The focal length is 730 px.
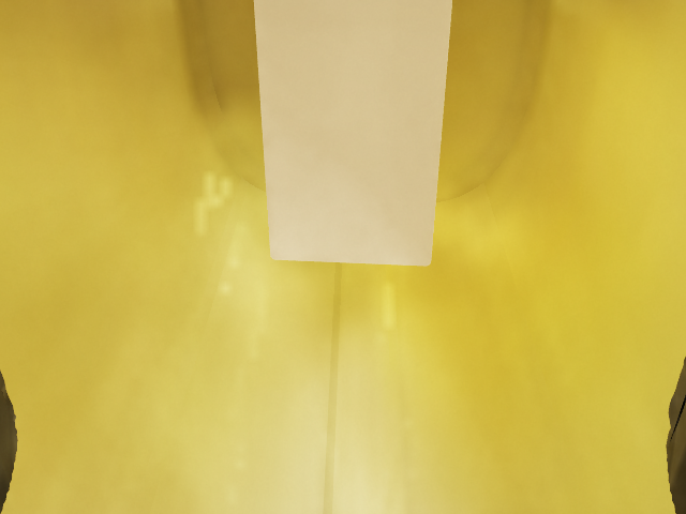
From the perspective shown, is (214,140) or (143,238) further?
(214,140)

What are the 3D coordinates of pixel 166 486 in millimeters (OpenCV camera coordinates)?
(-62, 81, 257)

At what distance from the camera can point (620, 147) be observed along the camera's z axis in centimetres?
26.1

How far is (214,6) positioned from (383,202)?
18.3cm

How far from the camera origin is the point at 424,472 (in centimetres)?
27.4

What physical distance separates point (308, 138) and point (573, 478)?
0.484 feet

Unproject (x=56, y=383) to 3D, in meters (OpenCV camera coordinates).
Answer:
(-0.089, 0.040, 0.229)

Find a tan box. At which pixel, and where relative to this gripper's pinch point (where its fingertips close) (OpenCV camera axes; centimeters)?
(347, 115), offset (0.2, -6.3, 13.5)

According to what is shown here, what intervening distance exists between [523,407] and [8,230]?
195 millimetres

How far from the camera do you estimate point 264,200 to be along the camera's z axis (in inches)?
16.06

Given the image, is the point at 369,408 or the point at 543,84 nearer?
the point at 369,408

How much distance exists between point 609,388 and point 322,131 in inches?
5.25

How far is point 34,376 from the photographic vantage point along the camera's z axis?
21.8 centimetres

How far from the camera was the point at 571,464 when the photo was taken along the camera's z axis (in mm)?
254

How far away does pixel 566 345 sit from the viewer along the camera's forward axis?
28.4 cm

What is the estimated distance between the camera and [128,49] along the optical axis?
0.292 m

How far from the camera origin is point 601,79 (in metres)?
0.278

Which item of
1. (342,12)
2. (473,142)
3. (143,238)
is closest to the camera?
(342,12)
